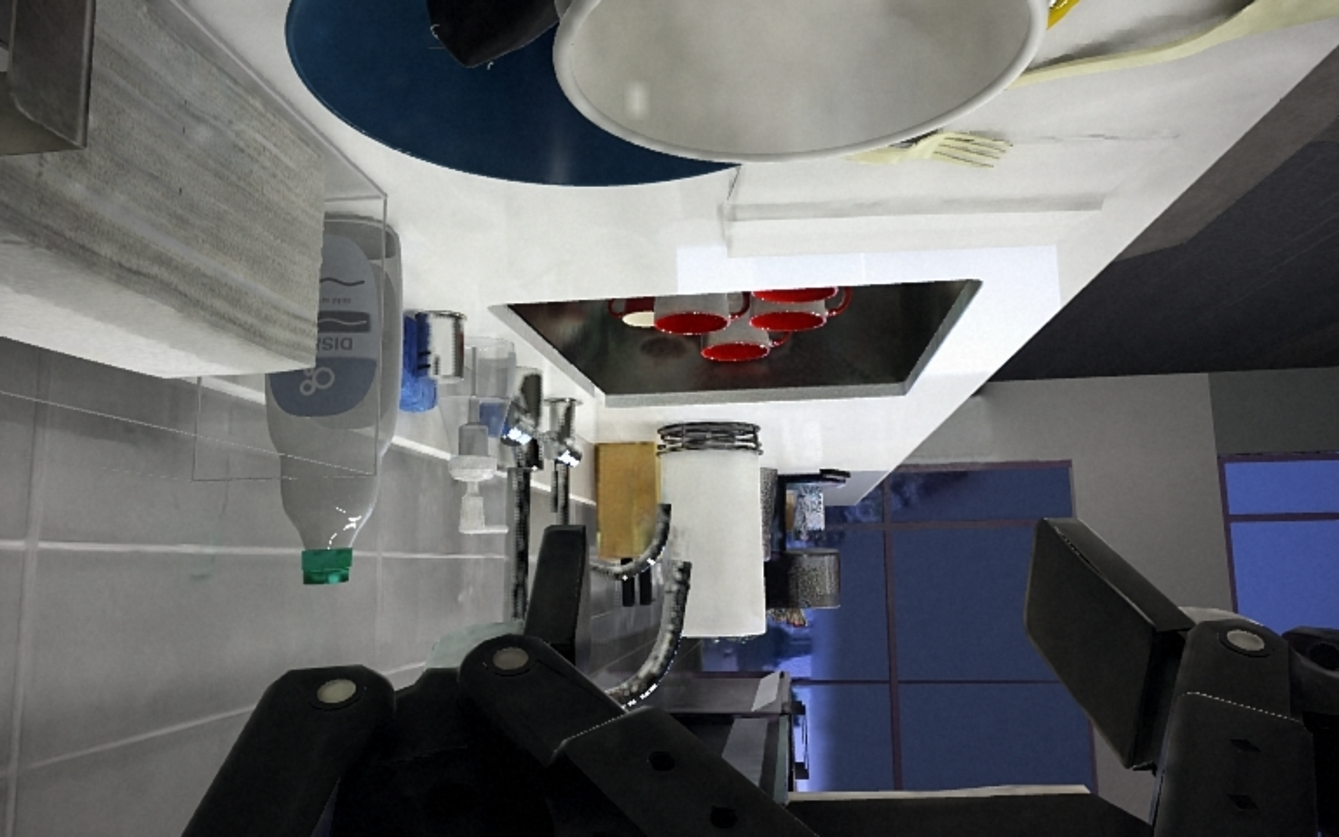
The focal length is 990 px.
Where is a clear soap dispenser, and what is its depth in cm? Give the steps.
Position in the image: (475, 421)
Endpoints: (468, 533), (479, 336)
Apparent size = √((479 − 468)² + (533 − 336)²) = 197 px
True size ≈ 18.4 cm
Distance from the camera = focal length × true size / apparent size = 990 × 18.4 / 197 = 92.5 cm
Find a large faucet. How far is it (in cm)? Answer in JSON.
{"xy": [668, 633], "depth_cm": 116.0}
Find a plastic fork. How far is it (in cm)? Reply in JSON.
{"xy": [867, 157], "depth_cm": 51.4}
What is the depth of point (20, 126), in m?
0.257
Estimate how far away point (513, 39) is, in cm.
29.8
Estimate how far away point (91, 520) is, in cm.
51.3
